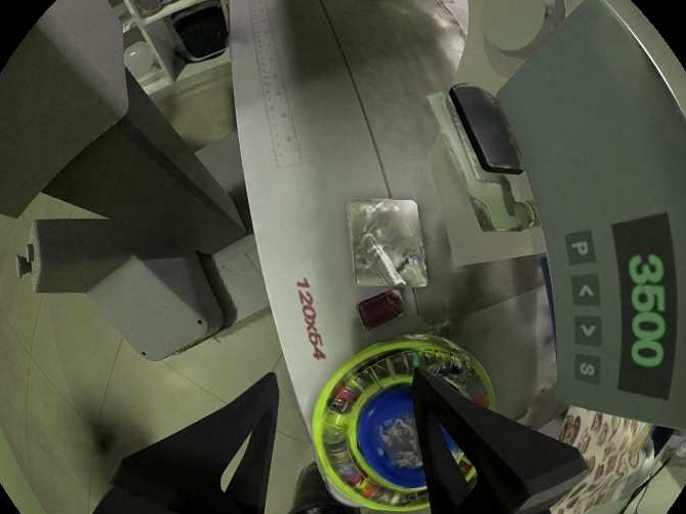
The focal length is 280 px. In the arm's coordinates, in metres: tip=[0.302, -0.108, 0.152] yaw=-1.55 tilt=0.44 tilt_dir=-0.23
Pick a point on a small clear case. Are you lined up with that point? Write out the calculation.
Small clear case: at (379, 247)
Where the gripper would land: (329, 343)
Offset right in the picture ≈ 0.035 m
Offset up in the picture ≈ 0.068 m
Picture right, in the arm's axes = (cos(yaw), sin(yaw)) = (cos(-1.55), sin(-1.55)) = (0.021, -1.000)
Picture up, in the arm's axes = (-sin(yaw), cos(yaw)) = (1.000, 0.021)
Move = offset right × picture right + offset up × picture up = 0.035 × (0.021, -1.000) + 0.068 × (1.000, 0.021) = (0.069, -0.034) m
Target = tip + move = (0.302, -0.108) + (0.069, -0.034) = (0.371, -0.142) m
Distance to move = √(0.069² + (-0.034)²) = 0.077 m
Lined up (within 0.02 m)? 0.077 ≥ 0.02, so no
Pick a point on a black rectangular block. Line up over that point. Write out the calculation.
Black rectangular block: at (486, 162)
Where the gripper would land: (329, 343)
Offset right in the picture ≈ 0.053 m
Offset up in the picture ≈ 0.088 m
Picture right, in the arm's axes = (cos(yaw), sin(yaw)) = (cos(-1.55), sin(-1.55)) = (0.021, -1.000)
Picture up, in the arm's axes = (-sin(yaw), cos(yaw)) = (1.000, 0.021)
Move = offset right × picture right + offset up × picture up = 0.053 × (0.021, -1.000) + 0.088 × (1.000, 0.021) = (0.089, -0.051) m
Target = tip + move = (0.302, -0.108) + (0.089, -0.051) = (0.391, -0.159) m
Distance to move = √(0.089² + (-0.051)²) = 0.103 m
Already lined up (within 0.02 m)? 0.103 ≥ 0.02, so no
